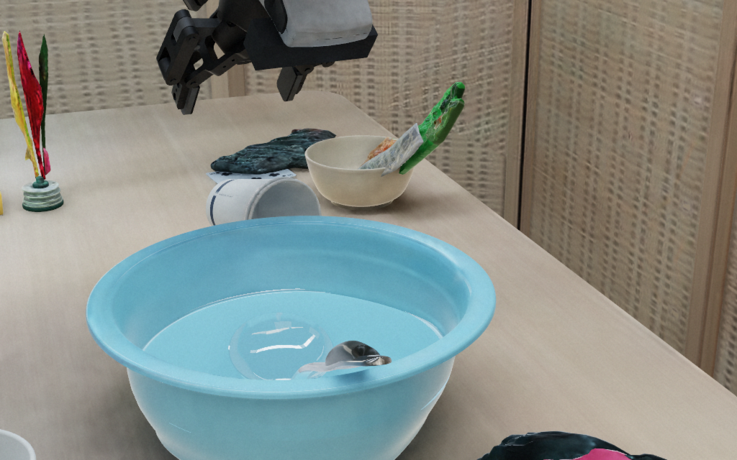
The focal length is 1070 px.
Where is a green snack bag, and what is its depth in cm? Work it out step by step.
Pixel: (452, 106)
Opposite edges: (399, 173), (464, 91)
Size in the image = sqrt((464 - 399)^2 + (173 - 91)^2) = 105 px
Real size: about 10.3 cm
Depth = focal length * real size / size in the image = 1070 * 10.3 / 105 = 105.0 cm
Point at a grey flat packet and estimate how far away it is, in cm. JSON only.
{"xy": [389, 155], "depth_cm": 105.0}
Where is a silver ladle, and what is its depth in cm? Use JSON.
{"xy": [363, 352], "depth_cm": 55.6}
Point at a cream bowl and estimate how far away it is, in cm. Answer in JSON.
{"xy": [337, 155], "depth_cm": 114.4}
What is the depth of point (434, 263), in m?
0.74
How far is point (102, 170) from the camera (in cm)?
121.0
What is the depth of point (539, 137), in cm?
168.3
